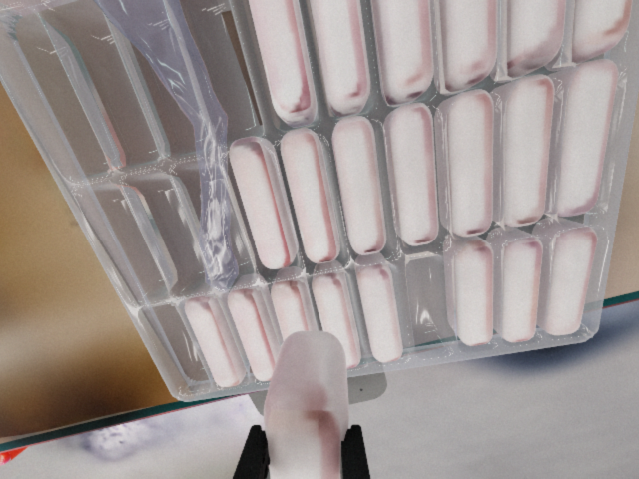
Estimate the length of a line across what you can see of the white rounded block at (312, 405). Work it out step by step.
Physical size: about 2.9 cm
Edge pixels: (263, 405), (349, 405)
Size in pixels = 349 - 263 = 86 px
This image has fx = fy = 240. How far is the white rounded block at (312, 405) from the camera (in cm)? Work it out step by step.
Distance from the camera = focal length * physical size / size in pixels = 240 * 2.9 / 86 = 8.1 cm
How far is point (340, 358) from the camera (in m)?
0.098
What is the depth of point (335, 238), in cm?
19.6
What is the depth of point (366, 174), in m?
0.177
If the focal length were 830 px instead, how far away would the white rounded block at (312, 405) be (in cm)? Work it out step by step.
Distance from the camera = focal length * physical size / size in pixels = 830 * 2.9 / 86 = 28.0 cm
